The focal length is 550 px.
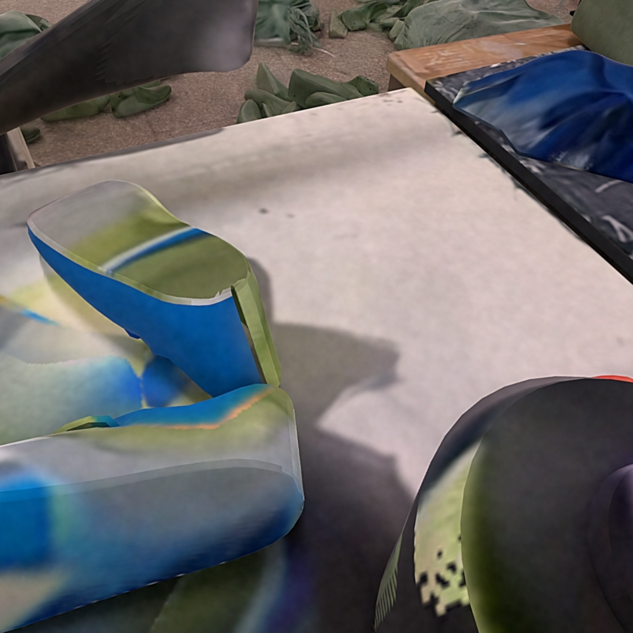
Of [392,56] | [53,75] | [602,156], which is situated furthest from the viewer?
[392,56]

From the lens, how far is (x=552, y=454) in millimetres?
163

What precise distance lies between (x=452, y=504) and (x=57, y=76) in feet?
1.551

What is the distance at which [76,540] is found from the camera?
0.228 meters

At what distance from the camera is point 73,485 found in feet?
0.731

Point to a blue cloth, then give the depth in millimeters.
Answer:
(521,106), 529 millimeters

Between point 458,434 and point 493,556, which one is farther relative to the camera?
point 458,434

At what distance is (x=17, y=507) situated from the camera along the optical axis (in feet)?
0.718

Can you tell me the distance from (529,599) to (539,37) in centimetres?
76.8

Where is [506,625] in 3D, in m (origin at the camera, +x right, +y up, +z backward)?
(0.047, -0.076, -0.136)

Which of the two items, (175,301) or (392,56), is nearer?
(175,301)

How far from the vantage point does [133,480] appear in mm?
224

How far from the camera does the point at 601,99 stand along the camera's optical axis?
495 mm

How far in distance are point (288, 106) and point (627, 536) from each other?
189.4cm

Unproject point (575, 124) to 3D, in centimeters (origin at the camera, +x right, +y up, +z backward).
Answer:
(23.1, 17.0, -48.9)

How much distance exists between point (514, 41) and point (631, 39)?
0.488 feet

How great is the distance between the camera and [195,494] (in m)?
0.229

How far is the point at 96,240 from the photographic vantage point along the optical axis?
32.6 cm
